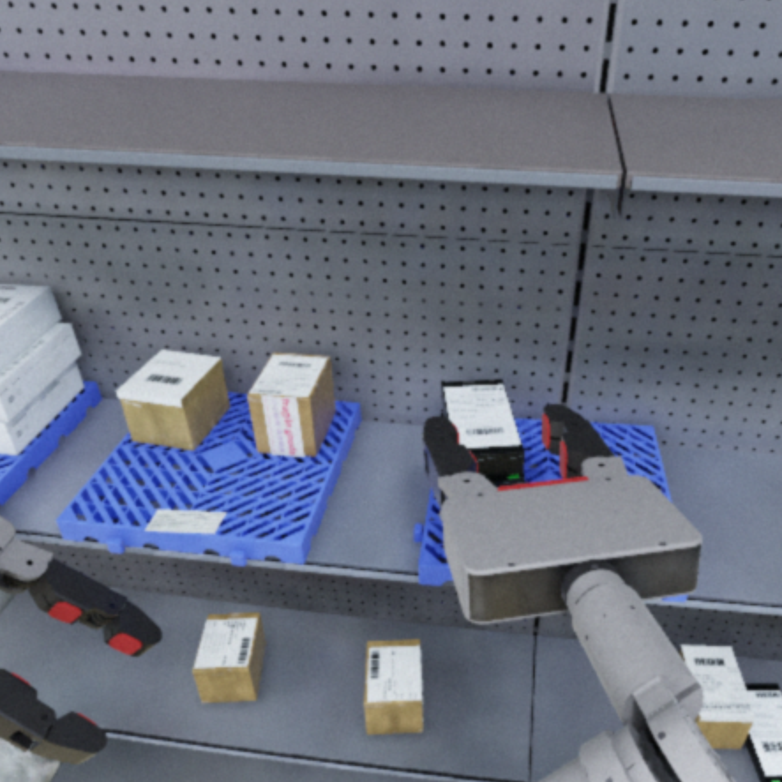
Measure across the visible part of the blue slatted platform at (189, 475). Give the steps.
True size ≈ 30.7 cm
Opposite edges: (99, 468), (335, 487)
Size in pixels = sqrt((335 - 99)^2 + (487 - 468)^2) = 237 px
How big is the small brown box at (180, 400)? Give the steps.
True size ≈ 15.6 cm
Opposite edges: (116, 391), (230, 407)
Size in pixels = sqrt((230 - 116)^2 + (407 - 391)^2) = 115 px
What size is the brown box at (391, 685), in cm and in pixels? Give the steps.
True size ≈ 14.1 cm
Opposite edges: (390, 641), (394, 732)
Size in pixels = sqrt((394 - 390)^2 + (732 - 641)^2) = 91 px
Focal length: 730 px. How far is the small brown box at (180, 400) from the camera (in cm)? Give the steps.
Distance from the camera = focal length * true size / size in pixels = 730 * 15.6 / 115 = 99.0 cm
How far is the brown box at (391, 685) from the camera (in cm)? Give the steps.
Distance from the camera = focal length * true size / size in pixels = 730 * 14.1 / 91 = 113.1 cm
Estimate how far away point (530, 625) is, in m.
1.33
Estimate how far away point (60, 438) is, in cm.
104.1
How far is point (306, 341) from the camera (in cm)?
101.6
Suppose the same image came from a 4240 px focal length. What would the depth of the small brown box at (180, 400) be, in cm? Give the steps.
Distance from the camera = focal length * true size / size in pixels = 4240 * 15.6 / 115 = 575.2 cm
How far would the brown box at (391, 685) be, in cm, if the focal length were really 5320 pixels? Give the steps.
Distance from the camera = focal length * true size / size in pixels = 5320 * 14.1 / 91 = 824.3 cm
